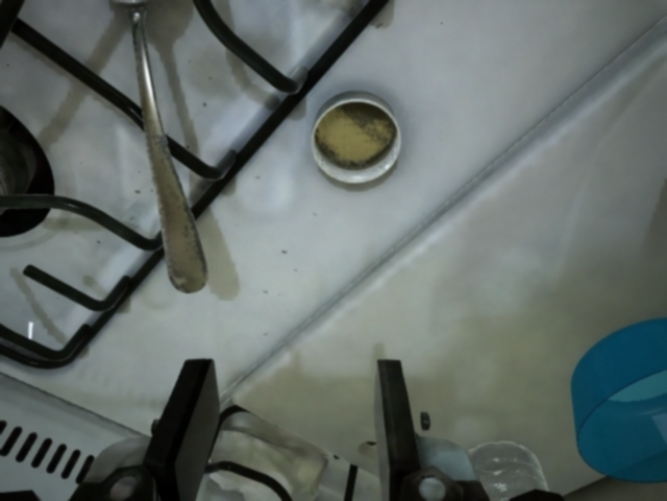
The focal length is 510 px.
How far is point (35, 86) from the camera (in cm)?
27.0
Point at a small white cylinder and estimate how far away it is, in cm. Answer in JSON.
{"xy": [361, 119], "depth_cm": 25.3}
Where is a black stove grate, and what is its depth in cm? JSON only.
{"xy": [296, 80], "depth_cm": 22.4}
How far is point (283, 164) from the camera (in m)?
0.27
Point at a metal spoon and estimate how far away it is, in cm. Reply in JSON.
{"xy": [184, 279], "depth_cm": 24.7}
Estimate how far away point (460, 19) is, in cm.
22.8
